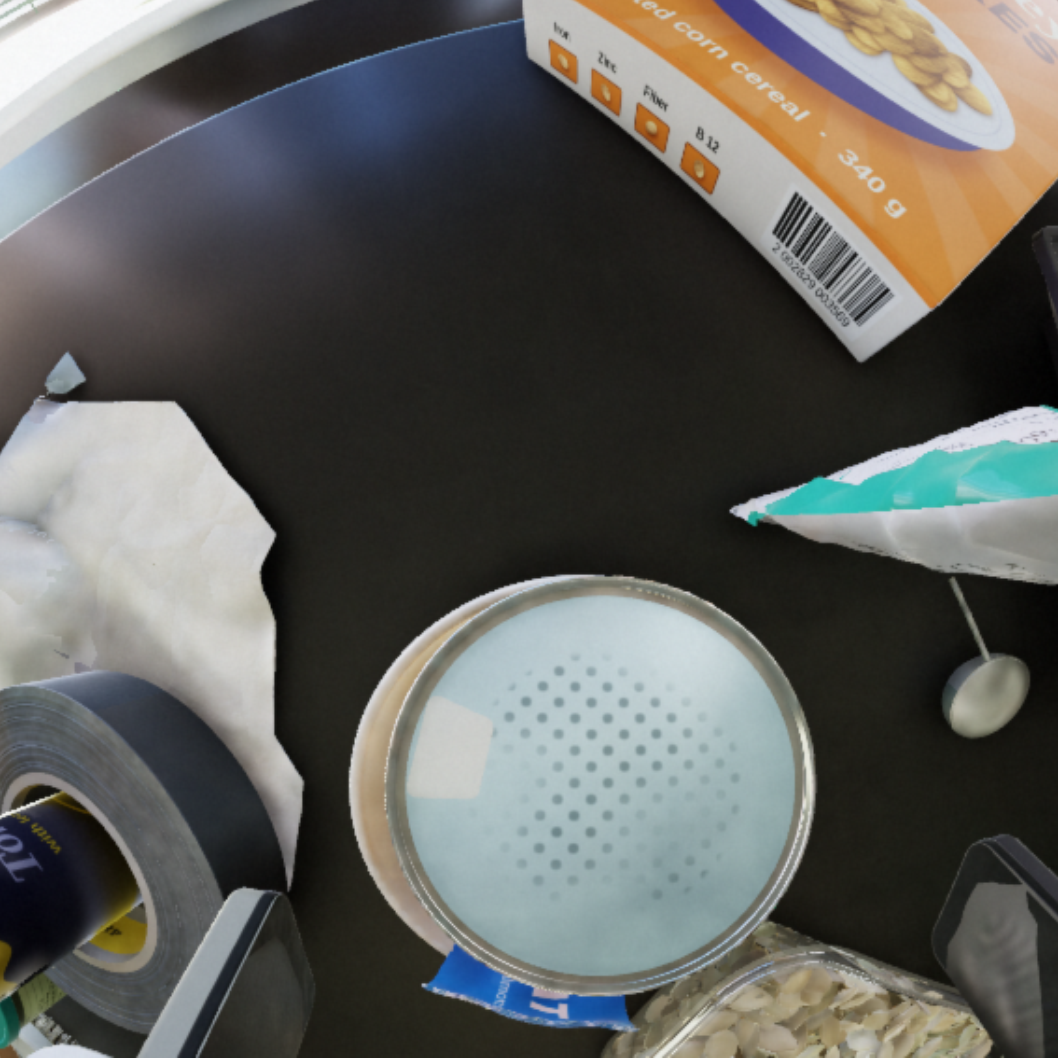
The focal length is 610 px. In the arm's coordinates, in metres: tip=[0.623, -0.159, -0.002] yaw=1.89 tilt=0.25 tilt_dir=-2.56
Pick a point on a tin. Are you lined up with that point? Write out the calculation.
Tin: at (584, 732)
Going straight down, the gripper lands at: (619, 795)
Offset right in the picture ≈ -0.007 m
Offset up in the picture ≈ 0.012 m
Picture right, in the arm's axes = (cos(yaw), sin(yaw)) = (cos(1.89), sin(1.89)) = (-0.314, 0.949)
Picture up, in the arm's axes = (-sin(yaw), cos(yaw)) = (-0.949, -0.314)
Move = offset right × picture right + offset up × picture up = -0.007 × (-0.314, 0.949) + 0.012 × (-0.949, -0.314) = (-0.009, -0.010) m
New position = tip + move = (0.623, -0.159) + (-0.009, -0.010) = (0.614, -0.169) m
Distance to move = √((-0.009)² + (-0.010)²) = 0.013 m
Lined up (within 0.02 m)? 0.013 < 0.02, so yes
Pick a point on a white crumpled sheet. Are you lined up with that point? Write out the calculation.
White crumpled sheet: at (135, 484)
Going straight down, the gripper lands at: (619, 795)
Offset right in the picture ≈ -0.190 m
Offset up in the picture ≈ 0.076 m
Picture right, in the arm's axes = (cos(yaw), sin(yaw)) = (cos(1.89), sin(1.89)) = (-0.314, 0.949)
Picture up, in the arm's axes = (-sin(yaw), cos(yaw)) = (-0.949, -0.314)
Move = offset right × picture right + offset up × picture up = -0.190 × (-0.314, 0.949) + 0.076 × (-0.949, -0.314) = (-0.012, -0.204) m
New position = tip + move = (0.623, -0.159) + (-0.012, -0.204) = (0.611, -0.363) m
Distance to move = √((-0.012)² + (-0.204)²) = 0.204 m
Lined up (within 0.02 m)? 0.204 ≥ 0.02, so no
